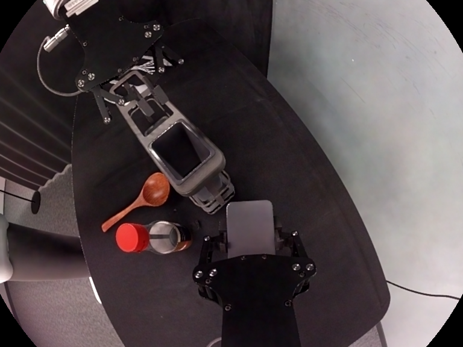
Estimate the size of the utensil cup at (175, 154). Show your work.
Real size ≈ 5.0 cm
Edge pixels: (162, 166), (198, 134)
Size in the image = √((198 - 162)² + (166 - 134)²) = 48 px
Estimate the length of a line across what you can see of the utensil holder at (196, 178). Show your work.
Real size ≈ 6.0 cm
Edge pixels: (157, 166), (197, 127)
Size in the image = √((197 - 157)² + (166 - 127)²) = 56 px
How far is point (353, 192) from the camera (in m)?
0.684
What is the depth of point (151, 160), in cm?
35.8
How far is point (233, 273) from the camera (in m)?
0.112
